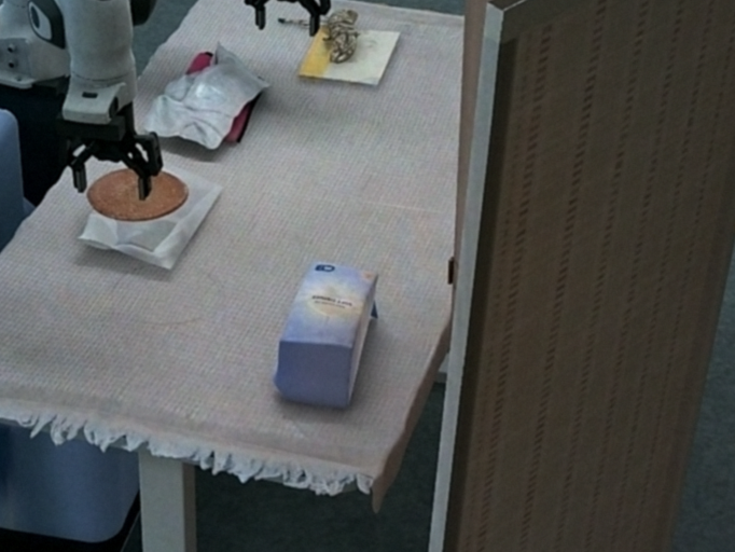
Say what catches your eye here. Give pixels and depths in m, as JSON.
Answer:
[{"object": "light blue tissue pack", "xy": [327, 374], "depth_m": 2.784}]

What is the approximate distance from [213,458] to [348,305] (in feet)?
0.968

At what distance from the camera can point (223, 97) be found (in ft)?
11.259

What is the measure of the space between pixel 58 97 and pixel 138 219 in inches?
21.82

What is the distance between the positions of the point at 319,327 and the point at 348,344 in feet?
0.168

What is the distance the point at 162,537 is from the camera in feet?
9.801

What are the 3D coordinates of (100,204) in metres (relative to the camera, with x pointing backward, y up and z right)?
(-3.117, 0.112, -0.418)

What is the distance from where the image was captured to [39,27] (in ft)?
8.951

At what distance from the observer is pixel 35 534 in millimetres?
3466

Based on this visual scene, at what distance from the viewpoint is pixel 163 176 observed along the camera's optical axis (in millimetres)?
3192

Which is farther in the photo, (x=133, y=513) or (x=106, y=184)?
(x=133, y=513)

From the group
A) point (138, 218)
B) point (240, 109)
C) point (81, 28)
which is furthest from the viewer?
point (240, 109)

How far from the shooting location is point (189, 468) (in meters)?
2.930

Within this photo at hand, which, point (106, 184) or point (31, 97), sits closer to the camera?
point (106, 184)

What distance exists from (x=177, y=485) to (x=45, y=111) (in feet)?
3.078

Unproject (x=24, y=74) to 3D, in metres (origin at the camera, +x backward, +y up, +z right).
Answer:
(-3.544, 0.358, -0.612)

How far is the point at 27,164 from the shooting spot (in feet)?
11.965

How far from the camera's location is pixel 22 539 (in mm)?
3454
